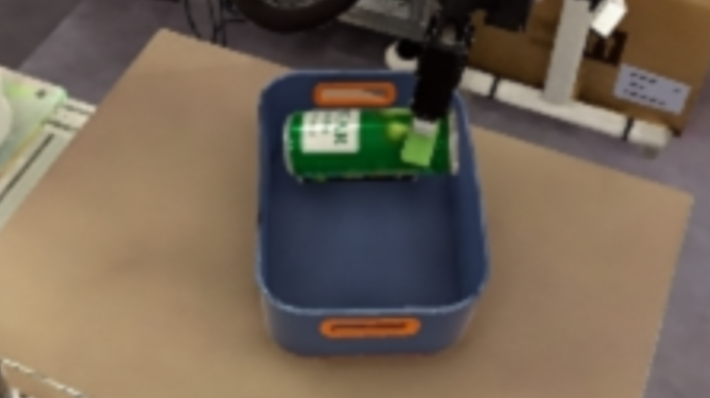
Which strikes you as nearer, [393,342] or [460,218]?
[393,342]

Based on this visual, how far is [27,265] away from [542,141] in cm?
154.5

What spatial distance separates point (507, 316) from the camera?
94.7cm

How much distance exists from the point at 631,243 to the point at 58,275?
1.767 ft

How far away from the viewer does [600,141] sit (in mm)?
2325

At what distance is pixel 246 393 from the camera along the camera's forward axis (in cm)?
88.7

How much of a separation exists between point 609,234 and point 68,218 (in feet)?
1.703

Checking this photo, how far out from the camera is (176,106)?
1098 mm

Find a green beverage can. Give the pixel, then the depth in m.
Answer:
(319, 148), 0.803 m

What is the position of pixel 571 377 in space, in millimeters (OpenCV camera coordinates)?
(187, 154, 909)

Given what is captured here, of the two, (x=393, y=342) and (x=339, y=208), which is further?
(x=339, y=208)

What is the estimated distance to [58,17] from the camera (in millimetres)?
2519

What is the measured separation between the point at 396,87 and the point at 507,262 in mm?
203

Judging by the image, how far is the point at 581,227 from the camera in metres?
1.016

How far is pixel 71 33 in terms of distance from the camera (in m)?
2.485

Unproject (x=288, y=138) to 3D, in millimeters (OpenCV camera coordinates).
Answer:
(-51, -47, 808)

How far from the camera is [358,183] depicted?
1033 millimetres
